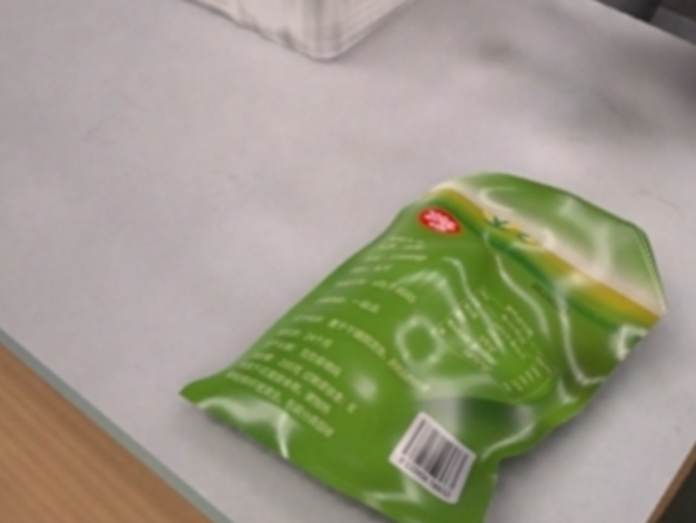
how far away is the green plastic food bag located at (411, 391) from pixel (307, 144) Answer: 215 millimetres
I'd like the distance from the camera to the green plastic food bag located at (411, 391). Answer: 362 millimetres
Camera-to-pixel (489, 228) range? Answer: 439 millimetres
Is the distance from the camera to pixel (436, 279) greater than the distance to pixel (591, 20)? (Y/N) Answer: N
How far would I have to move to get from pixel (237, 363) to pixel (631, 518) in a straight line? Answer: 191 millimetres
Checking: how far is pixel (631, 518) from my camera right now? Answer: 355 millimetres
Tell me how far it is between pixel (591, 20) and pixel (436, 279). Answer: 347 millimetres
